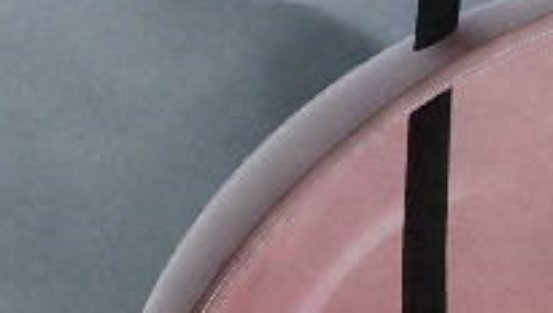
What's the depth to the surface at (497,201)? The camera is 0.193 m from the surface at (497,201).
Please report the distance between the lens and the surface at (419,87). The surface at (419,87) sits about 0.128 m away.
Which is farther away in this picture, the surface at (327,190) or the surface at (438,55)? The surface at (327,190), I'd say.
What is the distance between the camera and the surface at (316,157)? It's 0.129 m away.
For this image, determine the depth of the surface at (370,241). That's 0.188 m.
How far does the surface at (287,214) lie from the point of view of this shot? Depth: 0.128 m.
